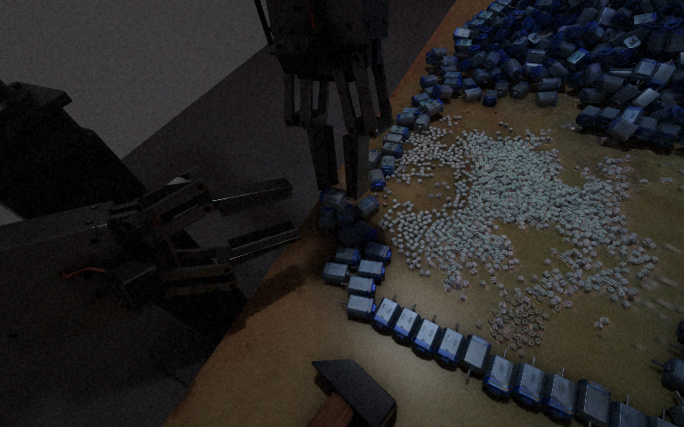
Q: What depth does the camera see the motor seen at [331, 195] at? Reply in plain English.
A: From the lens, the motor seen at [331, 195] is about 296 mm away.
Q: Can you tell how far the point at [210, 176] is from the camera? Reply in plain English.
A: The distance between the lens and the point at [210, 176] is 1667 mm.
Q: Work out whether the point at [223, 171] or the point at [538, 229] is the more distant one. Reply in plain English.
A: Given the point at [223, 171] and the point at [538, 229], the farther one from the lens is the point at [223, 171].
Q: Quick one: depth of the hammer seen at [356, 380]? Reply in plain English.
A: Looking through the camera, the hammer seen at [356, 380] is about 242 mm away.
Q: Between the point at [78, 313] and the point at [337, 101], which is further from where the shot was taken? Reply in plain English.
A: Between the point at [337, 101] and the point at [78, 313], the more distant from the lens is the point at [337, 101].
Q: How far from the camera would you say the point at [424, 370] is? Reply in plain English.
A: The depth of the point at [424, 370] is 262 mm.
